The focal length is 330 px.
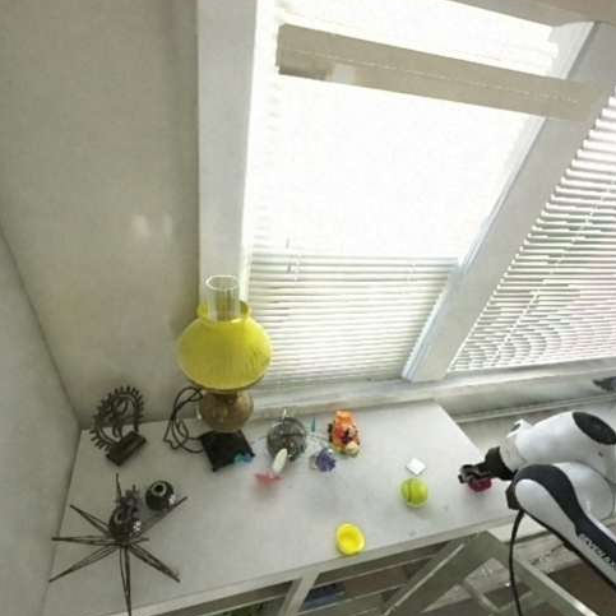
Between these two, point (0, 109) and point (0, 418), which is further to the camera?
point (0, 109)

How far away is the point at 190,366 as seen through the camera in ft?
1.98

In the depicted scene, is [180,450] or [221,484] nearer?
[221,484]

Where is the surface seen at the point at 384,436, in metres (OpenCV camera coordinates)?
(0.217, 0.426, 1.016)

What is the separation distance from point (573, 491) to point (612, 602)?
2.08m

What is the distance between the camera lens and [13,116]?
0.48 m

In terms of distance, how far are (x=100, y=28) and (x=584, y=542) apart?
3.379 feet

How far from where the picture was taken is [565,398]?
5.557 feet

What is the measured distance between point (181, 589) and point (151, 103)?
878mm

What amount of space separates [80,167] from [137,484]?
688 mm

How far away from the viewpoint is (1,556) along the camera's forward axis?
37.1 cm

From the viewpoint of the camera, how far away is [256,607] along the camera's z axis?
3.258 ft

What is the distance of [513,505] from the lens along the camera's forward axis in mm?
674

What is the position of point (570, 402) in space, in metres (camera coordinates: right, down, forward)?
(1.214, 0.503, 1.728)

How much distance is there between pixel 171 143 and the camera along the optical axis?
1.921 ft

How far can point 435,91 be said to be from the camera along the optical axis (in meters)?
0.61

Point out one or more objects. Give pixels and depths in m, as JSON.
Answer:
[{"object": "lamp glass chimney", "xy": [221, 287], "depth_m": 0.652}, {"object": "black flower-patterned pot", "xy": [162, 494], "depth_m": 0.638}, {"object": "colourful flower decoration", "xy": [279, 447], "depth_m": 0.810}, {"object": "metal starburst ornament", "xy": [125, 543], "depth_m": 0.480}, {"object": "lamp glass shade", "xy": [231, 348], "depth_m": 0.611}, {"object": "table lamp", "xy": [228, 415], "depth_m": 0.717}]

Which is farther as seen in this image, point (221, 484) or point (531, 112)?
point (221, 484)
